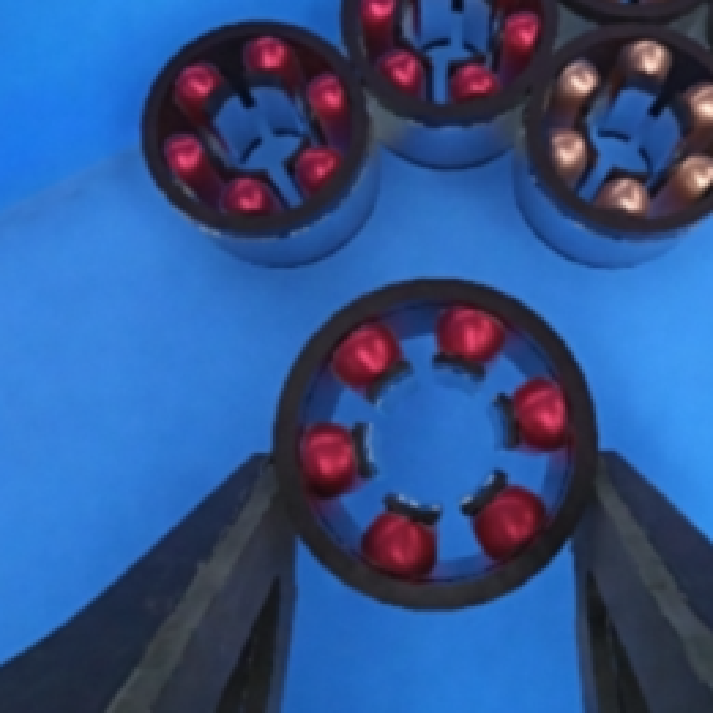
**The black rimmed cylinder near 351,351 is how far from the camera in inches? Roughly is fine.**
3 in.

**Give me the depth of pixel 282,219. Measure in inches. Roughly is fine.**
5 in.

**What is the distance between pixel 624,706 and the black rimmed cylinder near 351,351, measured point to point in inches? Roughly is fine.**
2 in.

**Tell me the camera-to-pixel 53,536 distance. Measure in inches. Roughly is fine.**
6 in.

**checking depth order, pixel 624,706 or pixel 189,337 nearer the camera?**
Pixel 624,706.

